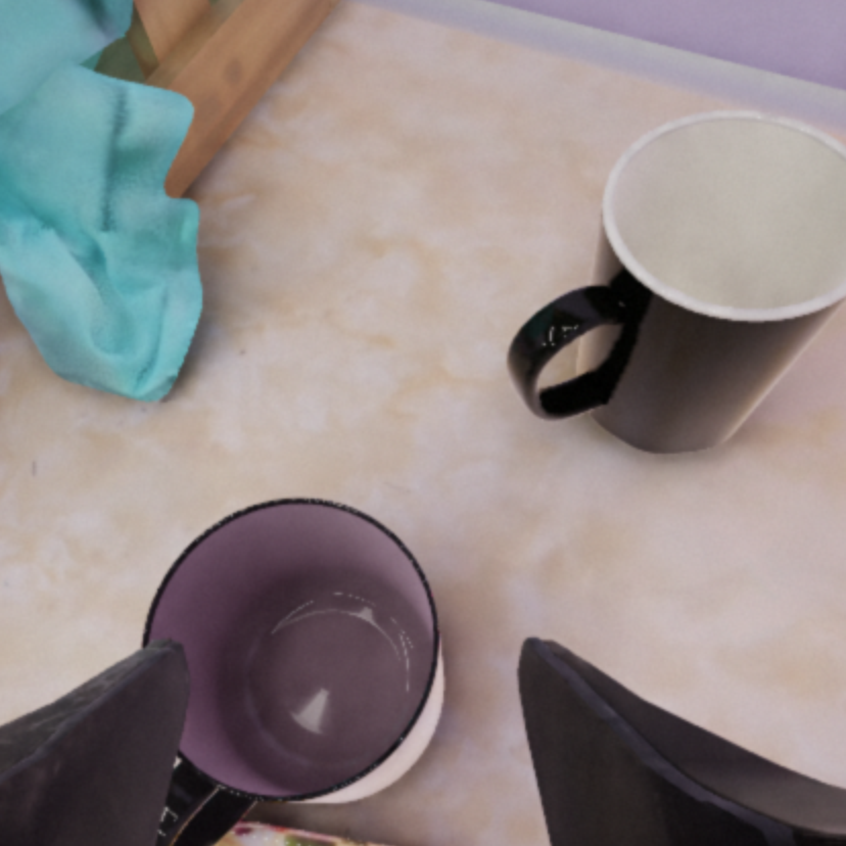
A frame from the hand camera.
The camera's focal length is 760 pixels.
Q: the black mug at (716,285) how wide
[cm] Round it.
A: roughly 8 cm
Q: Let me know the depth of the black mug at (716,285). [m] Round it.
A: Maybe 0.32 m.
